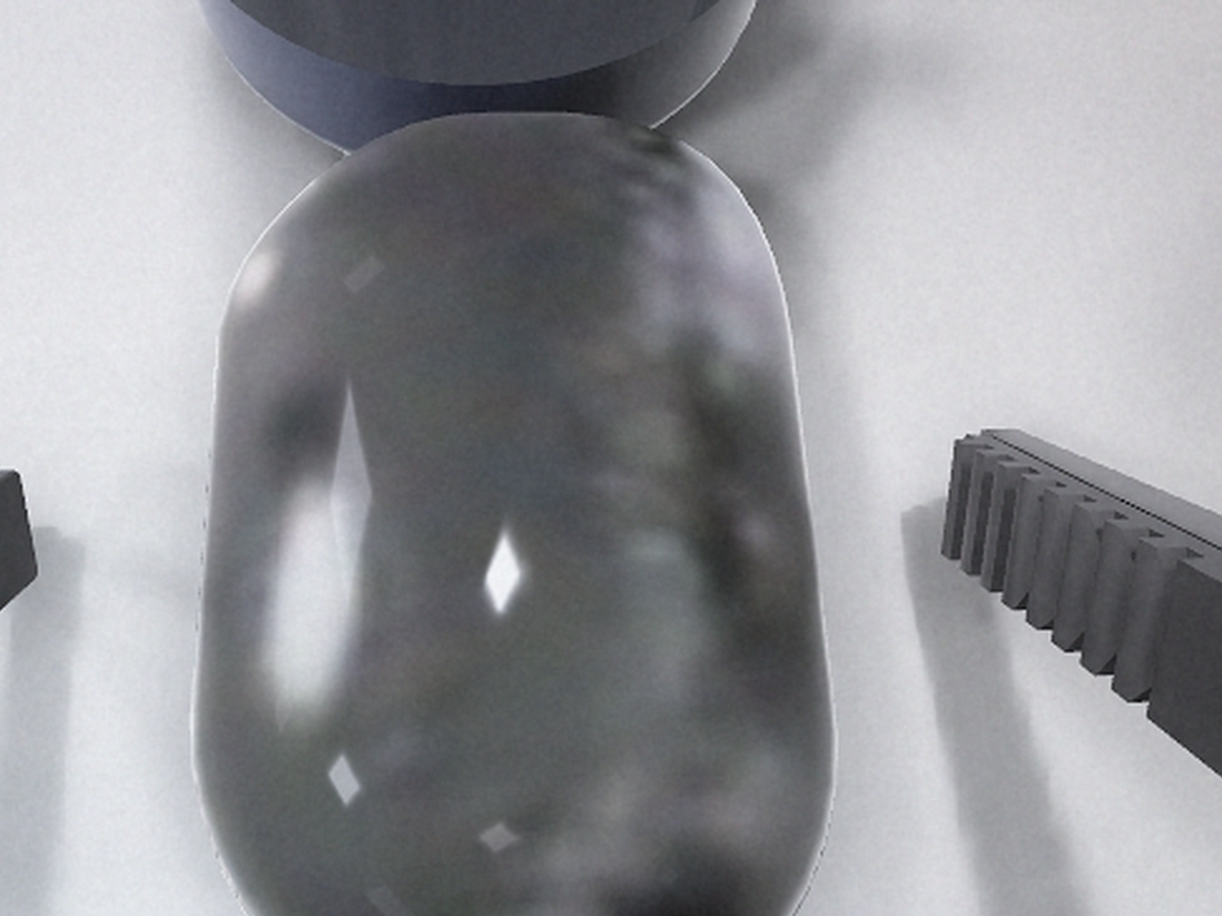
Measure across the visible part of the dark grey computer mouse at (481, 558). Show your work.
Real span ≈ 5.6 cm
Edges: (200, 558), (817, 558)
Apparent span = 817 - 200 = 617 px
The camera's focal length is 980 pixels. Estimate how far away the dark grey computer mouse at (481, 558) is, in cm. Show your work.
Depth = focal length · real span / apparent span = 980 · 5.6 / 617 = 8.9 cm
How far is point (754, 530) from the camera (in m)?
0.086
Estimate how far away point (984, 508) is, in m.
0.092
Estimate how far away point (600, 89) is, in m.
0.108
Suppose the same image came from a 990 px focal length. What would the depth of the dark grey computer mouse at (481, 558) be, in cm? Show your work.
Depth = focal length · real span / apparent span = 990 · 5.6 / 617 = 9.0 cm
